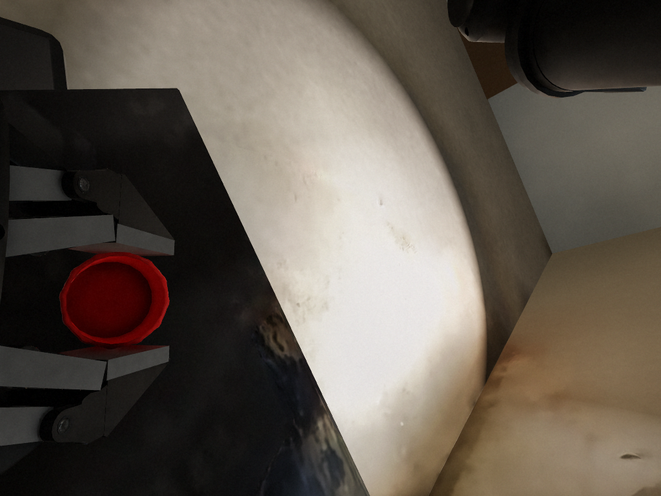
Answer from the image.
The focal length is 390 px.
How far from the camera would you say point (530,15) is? 0.263 m.
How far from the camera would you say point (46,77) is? 0.811 m.
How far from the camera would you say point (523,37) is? 0.270 m.
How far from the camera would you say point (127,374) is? 0.127 m.
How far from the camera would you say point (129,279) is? 0.170 m.
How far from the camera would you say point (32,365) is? 0.091 m.
